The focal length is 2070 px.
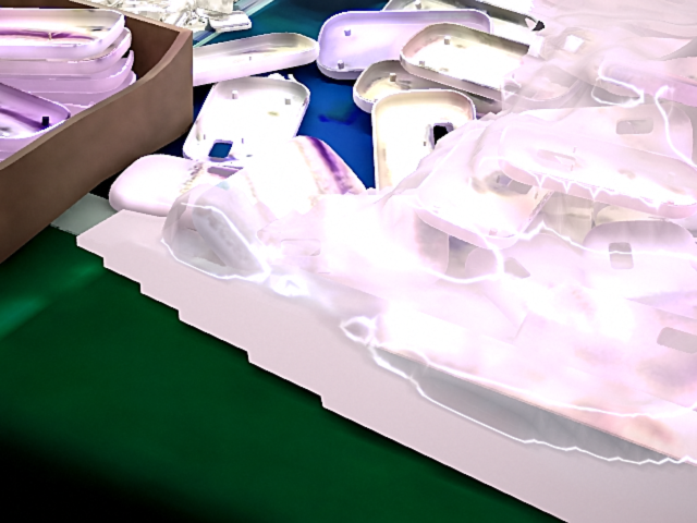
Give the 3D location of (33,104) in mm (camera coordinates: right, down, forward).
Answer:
(-139, -69, 910)

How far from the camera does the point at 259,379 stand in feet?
2.61

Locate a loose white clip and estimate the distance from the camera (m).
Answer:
[243, 19], 1.072 m

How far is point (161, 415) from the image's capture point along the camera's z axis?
77.4 cm

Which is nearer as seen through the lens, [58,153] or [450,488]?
[450,488]

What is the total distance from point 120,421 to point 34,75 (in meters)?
0.24

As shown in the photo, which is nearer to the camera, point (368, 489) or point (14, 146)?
point (368, 489)

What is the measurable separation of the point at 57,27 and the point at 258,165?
0.13 meters

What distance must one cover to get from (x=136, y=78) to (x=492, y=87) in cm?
16.7

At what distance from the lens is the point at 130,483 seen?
0.74m

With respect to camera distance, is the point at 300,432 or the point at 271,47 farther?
the point at 271,47

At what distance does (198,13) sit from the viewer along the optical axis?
1065 millimetres

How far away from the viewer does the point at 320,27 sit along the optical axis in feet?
3.53

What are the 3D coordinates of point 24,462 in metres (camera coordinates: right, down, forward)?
(-0.117, 0.073, 0.748)

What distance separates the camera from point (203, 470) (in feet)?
2.45

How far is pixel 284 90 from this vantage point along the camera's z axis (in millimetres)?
1008

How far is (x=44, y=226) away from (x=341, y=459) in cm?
20.0

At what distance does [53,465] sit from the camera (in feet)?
2.45

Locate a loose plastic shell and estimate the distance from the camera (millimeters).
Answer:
(306,49), 1037 millimeters
